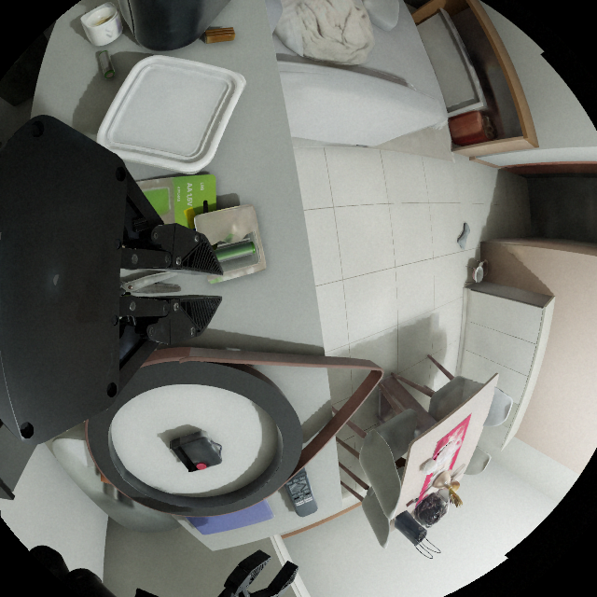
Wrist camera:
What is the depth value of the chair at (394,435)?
52.7 inches.
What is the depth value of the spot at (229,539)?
14.8 inches.
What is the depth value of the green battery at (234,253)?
10.4 inches.
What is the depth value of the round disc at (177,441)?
10.7 inches.
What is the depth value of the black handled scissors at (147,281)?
9.6 inches.
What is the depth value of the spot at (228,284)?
11.1 inches.
